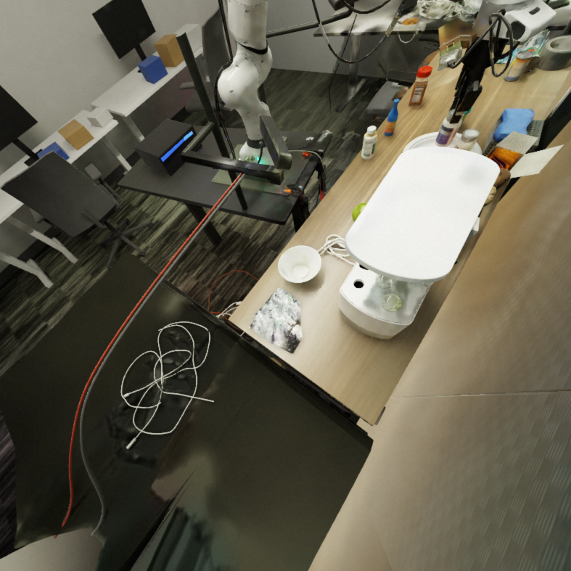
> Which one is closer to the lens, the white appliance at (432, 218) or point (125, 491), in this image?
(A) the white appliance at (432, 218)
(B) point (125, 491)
A
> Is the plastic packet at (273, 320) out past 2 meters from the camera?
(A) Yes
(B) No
B
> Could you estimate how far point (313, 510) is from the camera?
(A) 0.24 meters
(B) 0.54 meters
B
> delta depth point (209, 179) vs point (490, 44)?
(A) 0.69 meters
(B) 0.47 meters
A
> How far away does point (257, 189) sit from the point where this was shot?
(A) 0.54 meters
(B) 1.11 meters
B
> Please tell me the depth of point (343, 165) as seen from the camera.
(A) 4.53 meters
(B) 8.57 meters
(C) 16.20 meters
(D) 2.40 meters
D
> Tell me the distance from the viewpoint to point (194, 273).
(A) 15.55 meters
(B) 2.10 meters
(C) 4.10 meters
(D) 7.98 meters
B
